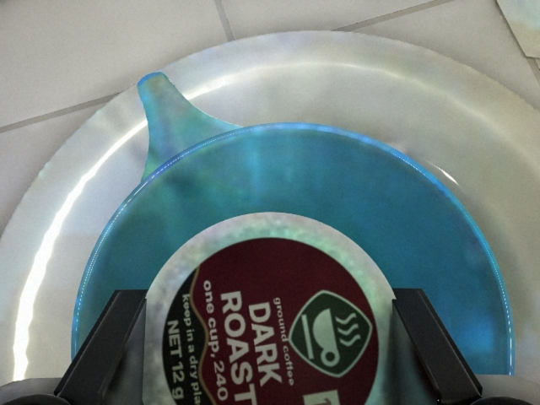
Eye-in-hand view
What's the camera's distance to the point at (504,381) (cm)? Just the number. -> 8.5
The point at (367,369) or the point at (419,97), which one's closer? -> point at (367,369)
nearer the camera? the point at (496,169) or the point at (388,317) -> point at (388,317)
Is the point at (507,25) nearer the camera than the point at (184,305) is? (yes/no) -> no
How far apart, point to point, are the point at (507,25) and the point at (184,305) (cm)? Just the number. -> 18.9
